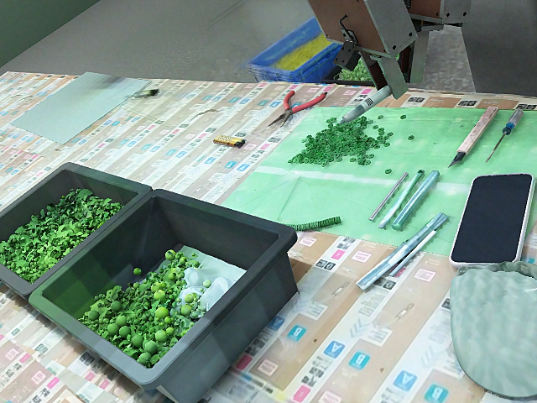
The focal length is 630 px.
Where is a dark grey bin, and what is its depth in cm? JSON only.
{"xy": [243, 312], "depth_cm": 74.1}
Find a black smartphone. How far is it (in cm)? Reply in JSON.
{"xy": [503, 214], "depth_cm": 76.1}
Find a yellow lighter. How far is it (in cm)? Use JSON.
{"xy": [231, 142], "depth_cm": 119.8}
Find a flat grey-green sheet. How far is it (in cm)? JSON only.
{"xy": [75, 117], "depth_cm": 168.5}
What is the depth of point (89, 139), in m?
1.523
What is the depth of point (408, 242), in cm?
79.0
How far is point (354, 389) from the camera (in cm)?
66.0
